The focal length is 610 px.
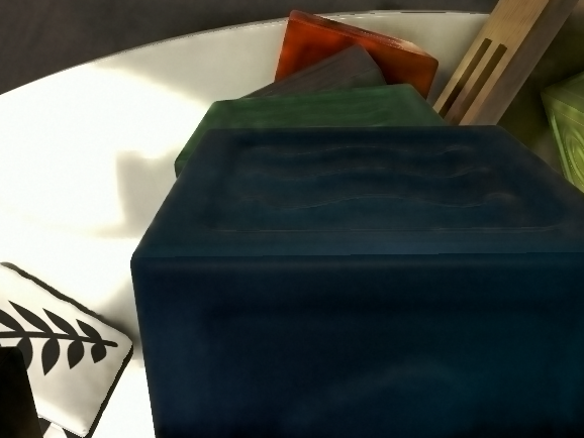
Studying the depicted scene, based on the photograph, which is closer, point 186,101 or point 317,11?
point 186,101

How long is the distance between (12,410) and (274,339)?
0.101ft

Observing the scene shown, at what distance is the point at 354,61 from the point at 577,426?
131 mm

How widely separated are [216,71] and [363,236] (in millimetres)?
215

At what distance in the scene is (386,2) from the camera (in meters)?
0.918

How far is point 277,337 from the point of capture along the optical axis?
6.5 cm

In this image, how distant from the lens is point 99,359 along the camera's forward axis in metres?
0.279

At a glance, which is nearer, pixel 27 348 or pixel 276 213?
pixel 276 213

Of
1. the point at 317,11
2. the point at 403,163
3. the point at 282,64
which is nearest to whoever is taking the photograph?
the point at 403,163

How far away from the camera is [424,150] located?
3.79 inches

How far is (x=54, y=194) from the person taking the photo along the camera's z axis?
286 millimetres

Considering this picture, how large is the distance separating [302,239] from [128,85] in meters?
0.224

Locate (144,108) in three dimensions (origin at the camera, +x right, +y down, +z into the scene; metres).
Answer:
(-0.064, -0.048, 0.270)

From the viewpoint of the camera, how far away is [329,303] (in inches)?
2.44

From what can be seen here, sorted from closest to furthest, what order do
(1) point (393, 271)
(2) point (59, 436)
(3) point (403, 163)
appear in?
(1) point (393, 271) < (3) point (403, 163) < (2) point (59, 436)

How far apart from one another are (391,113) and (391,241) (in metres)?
0.076

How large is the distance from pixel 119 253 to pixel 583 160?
0.212 metres

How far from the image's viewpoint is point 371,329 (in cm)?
6.4

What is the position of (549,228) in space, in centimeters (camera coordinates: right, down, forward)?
(2.7, 0.1, 6.4)

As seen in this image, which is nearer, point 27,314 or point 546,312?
point 546,312

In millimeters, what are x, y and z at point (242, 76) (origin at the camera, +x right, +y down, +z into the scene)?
(-21, -61, 264)

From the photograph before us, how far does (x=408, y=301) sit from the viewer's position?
2.43 inches

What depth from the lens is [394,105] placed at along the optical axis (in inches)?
5.47
